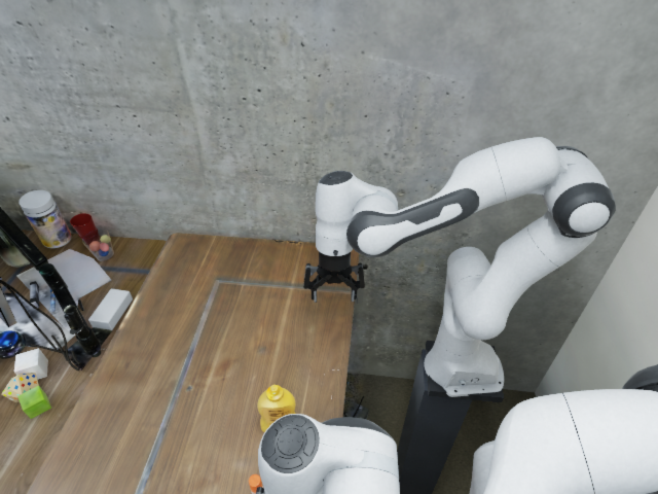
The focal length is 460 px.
Operator: I'd like the distance from the camera to the cylindrical container near <46, 214>.
Robot: 1.70 metres.
Operator: What's the range from the camera to the white box near <101, 318>?
Robot: 1.49 metres.
Operator: Can you tell how far the spot at <52, 198> is from the camera?
Robot: 1.76 metres.
Operator: How far into the scene is the white cube block near <31, 358>, counting from the camera?
Robot: 1.36 metres.
Operator: The white cube block near <31, 358> from the green cube block near <30, 404>, distance?
Robot: 0.15 metres.
Operator: How far off is the spot at <210, 336> from whoever took this picture?
Robot: 1.43 metres.
Operator: I need to know: is the green cube block near <30, 404> nearer the camera than the red cup near <83, 227> is? Reply YES or NO.
Robot: YES.
Operator: closer one? the spot at <622, 418> / the spot at <637, 46>
Robot: The spot at <622, 418>.
